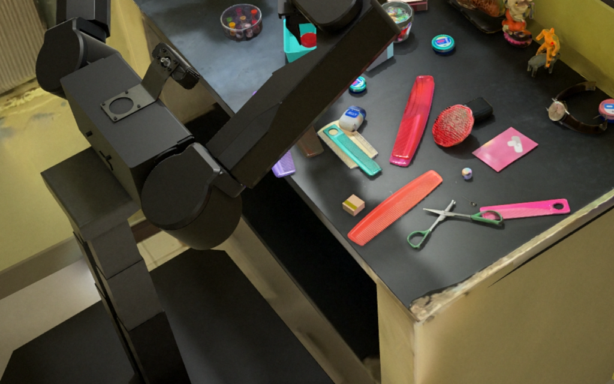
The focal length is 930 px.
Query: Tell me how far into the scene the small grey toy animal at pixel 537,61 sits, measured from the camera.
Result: 1.74m
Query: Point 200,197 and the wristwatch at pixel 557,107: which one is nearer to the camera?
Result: point 200,197
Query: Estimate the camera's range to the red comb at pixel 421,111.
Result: 1.72m
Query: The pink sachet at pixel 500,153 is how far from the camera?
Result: 1.65m
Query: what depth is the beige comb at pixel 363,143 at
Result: 1.70m
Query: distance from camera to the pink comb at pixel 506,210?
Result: 1.57m
